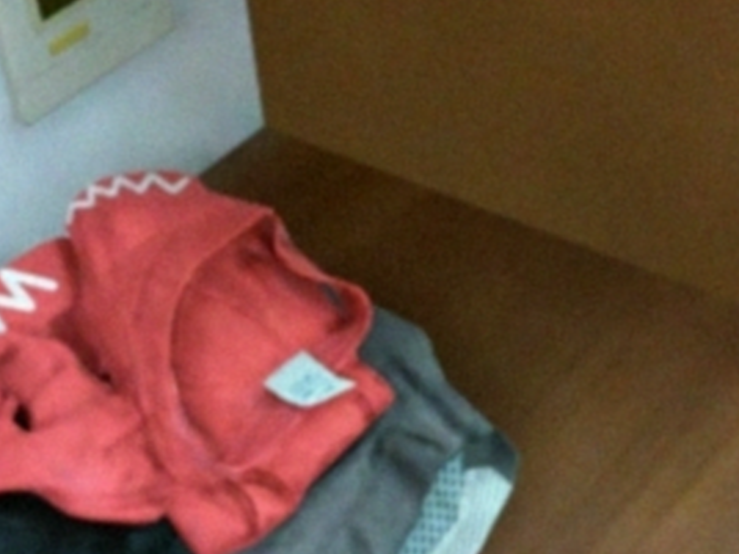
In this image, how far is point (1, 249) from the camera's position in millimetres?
1024

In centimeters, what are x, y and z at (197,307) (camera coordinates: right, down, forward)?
(-9.4, 1.7, 87.5)

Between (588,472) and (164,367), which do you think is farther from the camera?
(588,472)

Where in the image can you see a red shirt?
(161, 373)

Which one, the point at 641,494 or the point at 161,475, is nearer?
the point at 161,475

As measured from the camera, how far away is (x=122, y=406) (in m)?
0.822

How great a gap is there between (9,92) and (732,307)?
0.467m

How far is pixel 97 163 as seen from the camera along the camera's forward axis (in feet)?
3.501

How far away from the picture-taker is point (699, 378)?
3.146 ft

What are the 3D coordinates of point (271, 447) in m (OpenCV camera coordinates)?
(-0.049, 0.086, 0.799)

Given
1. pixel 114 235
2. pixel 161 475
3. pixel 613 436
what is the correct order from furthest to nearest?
pixel 613 436 > pixel 114 235 > pixel 161 475

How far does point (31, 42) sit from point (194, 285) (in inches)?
7.82

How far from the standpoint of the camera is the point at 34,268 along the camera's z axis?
88.9 cm

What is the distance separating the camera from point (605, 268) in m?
1.043

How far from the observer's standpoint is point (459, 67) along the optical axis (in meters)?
1.035

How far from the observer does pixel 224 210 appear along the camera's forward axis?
0.916 m

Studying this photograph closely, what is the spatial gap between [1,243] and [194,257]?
207 millimetres

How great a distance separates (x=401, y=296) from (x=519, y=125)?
0.440ft
